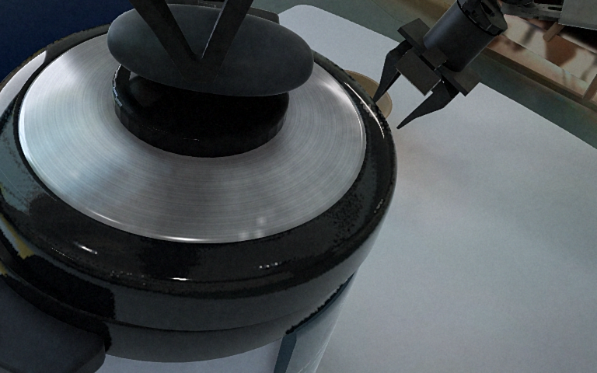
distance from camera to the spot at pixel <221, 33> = 27.6 cm
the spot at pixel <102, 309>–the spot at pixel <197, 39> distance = 14.4 cm
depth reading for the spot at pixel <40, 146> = 32.3 cm
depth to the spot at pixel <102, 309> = 30.4 cm
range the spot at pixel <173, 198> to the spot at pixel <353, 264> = 10.6 cm
